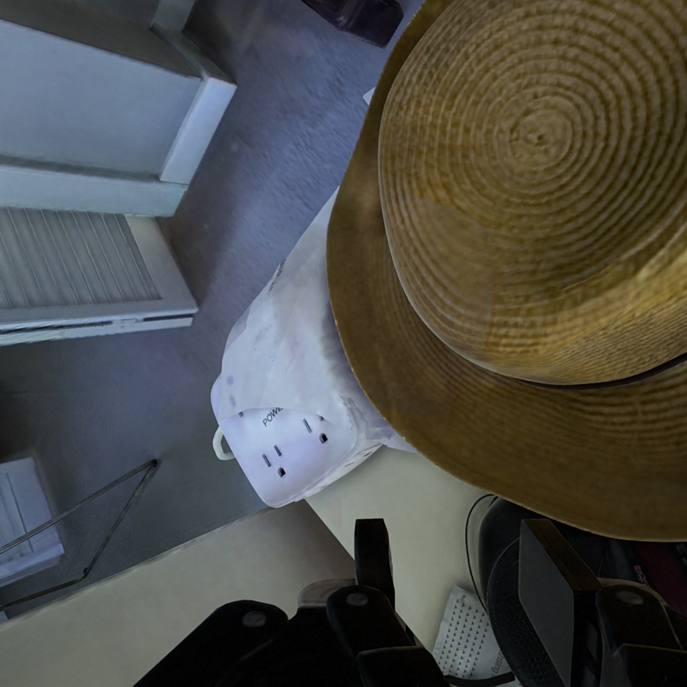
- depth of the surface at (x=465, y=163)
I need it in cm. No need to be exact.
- That's 25 cm.
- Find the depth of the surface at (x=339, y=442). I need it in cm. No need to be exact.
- Depth: 39 cm.
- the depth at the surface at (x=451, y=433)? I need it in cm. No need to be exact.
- Roughly 35 cm.
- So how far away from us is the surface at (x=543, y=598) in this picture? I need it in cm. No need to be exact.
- 15 cm.
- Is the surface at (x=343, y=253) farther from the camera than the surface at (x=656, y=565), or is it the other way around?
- Looks like the surface at (x=343, y=253).
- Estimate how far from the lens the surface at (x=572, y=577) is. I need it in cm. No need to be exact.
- The camera is 13 cm from the surface at (x=572, y=577).
